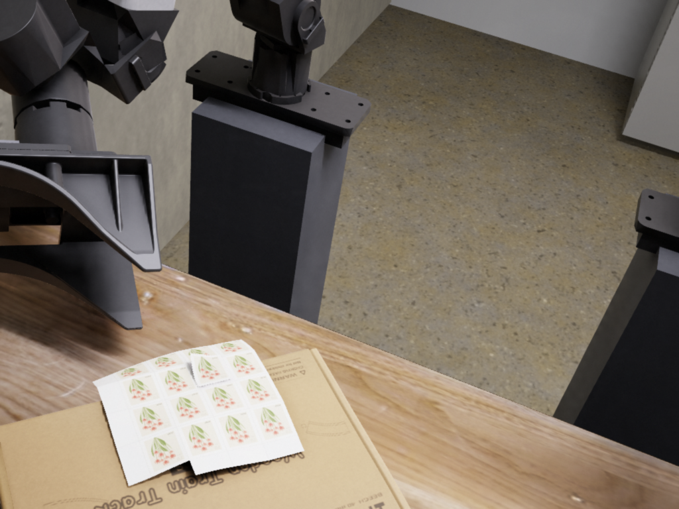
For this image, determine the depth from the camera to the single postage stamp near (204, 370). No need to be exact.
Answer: about 51 centimeters
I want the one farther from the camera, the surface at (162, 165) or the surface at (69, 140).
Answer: the surface at (162, 165)
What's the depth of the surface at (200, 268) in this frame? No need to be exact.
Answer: about 101 centimeters
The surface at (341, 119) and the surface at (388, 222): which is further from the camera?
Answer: the surface at (388, 222)
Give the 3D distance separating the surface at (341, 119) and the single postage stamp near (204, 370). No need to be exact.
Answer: about 42 centimeters
